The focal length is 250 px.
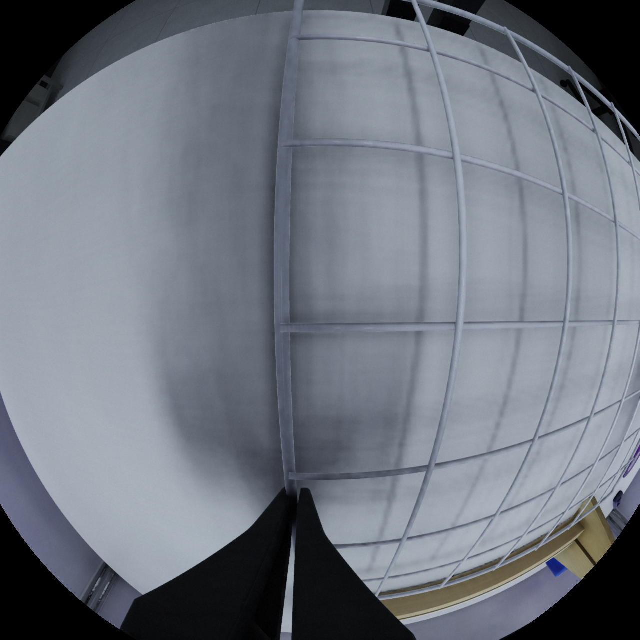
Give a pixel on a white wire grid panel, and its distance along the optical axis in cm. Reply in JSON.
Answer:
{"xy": [283, 189], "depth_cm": 5.8}

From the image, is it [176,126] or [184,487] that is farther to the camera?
[184,487]

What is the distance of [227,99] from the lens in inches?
2.79

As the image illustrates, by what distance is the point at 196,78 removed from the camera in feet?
0.221

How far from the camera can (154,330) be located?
0.289 feet

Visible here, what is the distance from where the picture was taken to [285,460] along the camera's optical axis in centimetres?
7.3

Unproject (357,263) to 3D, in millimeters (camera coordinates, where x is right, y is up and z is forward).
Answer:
(13, 19, 84)

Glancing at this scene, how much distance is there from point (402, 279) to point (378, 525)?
0.438ft

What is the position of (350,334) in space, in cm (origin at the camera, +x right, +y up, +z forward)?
(1.1, -0.5, 8.9)

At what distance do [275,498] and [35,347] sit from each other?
0.178m

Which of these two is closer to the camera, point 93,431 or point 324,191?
point 324,191

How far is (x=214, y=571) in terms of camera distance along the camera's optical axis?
0.031 m

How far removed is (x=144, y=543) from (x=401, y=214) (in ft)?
1.002

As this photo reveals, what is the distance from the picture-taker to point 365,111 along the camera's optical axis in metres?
0.073

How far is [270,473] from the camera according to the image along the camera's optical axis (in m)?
0.101

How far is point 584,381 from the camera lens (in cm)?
9.6

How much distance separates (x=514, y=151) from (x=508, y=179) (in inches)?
0.71

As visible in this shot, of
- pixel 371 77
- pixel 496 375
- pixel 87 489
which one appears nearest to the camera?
pixel 371 77
